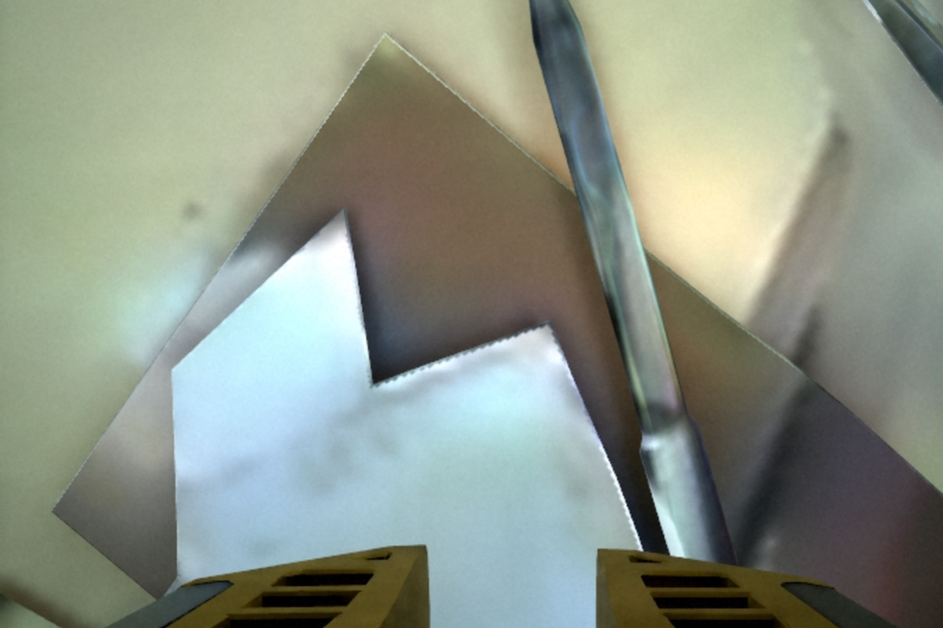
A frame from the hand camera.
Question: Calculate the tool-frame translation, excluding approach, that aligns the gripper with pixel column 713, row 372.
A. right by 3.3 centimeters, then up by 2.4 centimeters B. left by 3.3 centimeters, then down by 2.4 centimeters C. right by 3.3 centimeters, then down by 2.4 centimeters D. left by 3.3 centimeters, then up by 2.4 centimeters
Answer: A.

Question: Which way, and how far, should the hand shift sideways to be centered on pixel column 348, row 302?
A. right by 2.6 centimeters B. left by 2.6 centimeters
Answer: B.

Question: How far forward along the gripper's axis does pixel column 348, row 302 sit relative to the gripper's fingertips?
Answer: 2.3 centimeters

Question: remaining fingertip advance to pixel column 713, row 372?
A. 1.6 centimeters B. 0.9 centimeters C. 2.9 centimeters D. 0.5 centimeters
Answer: C.

